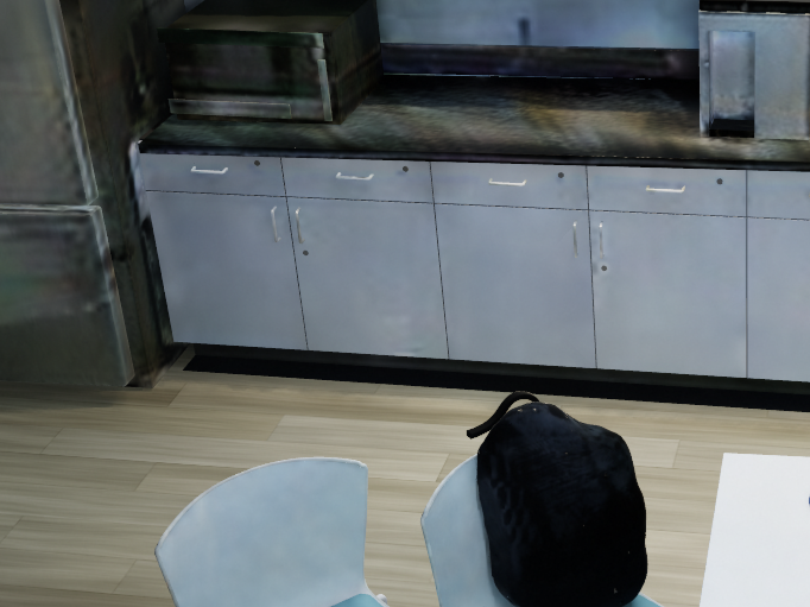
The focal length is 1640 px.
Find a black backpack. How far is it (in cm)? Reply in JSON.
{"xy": [539, 512], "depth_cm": 325.6}
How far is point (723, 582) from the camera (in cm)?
299.8
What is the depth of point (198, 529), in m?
3.219
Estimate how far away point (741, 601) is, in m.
2.946
